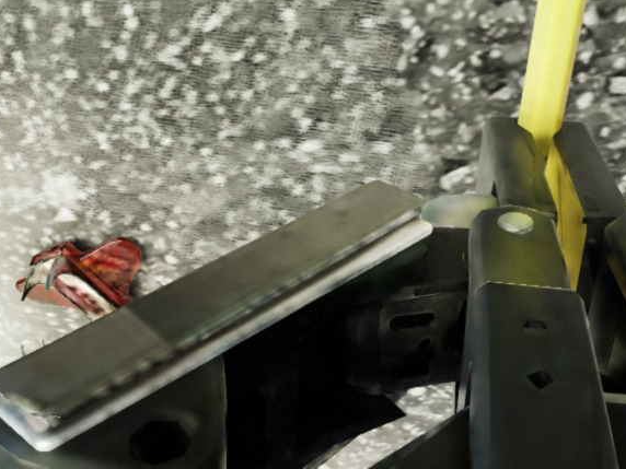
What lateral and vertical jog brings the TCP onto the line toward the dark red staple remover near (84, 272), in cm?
left 10.5, down 6.0
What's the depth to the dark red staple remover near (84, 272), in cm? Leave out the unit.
25.2
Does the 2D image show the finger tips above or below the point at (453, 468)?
above
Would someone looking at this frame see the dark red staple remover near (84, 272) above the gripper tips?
no
